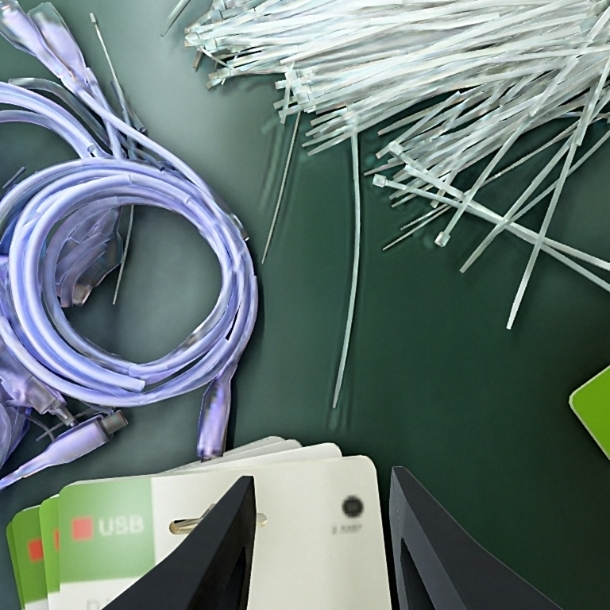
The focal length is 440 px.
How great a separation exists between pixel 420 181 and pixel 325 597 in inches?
5.67

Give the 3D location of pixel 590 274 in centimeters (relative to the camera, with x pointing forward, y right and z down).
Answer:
(15.8, 10.2, -1.1)

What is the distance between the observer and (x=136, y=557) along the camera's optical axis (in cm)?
14.0

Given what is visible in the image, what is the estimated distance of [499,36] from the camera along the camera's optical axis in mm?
165

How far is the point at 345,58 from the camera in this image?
0.172 m

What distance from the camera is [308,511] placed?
140 millimetres

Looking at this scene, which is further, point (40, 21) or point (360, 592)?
point (40, 21)

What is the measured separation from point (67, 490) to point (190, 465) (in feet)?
0.128

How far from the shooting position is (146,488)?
14.3 centimetres

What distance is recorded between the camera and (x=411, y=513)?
81 millimetres

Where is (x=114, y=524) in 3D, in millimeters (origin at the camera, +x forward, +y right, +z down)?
(142, -61, 70)

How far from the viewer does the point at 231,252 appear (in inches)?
6.31

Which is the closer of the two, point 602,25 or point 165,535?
point 165,535

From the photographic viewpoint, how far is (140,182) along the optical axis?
15.3 cm

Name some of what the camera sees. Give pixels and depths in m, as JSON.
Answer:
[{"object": "loose zip tie", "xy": [344, 360], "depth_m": 0.161}, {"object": "white zip tie", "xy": [365, 34], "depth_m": 0.165}]

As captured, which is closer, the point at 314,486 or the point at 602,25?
the point at 314,486

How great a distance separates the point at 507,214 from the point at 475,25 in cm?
7.6

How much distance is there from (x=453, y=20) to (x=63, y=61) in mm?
153
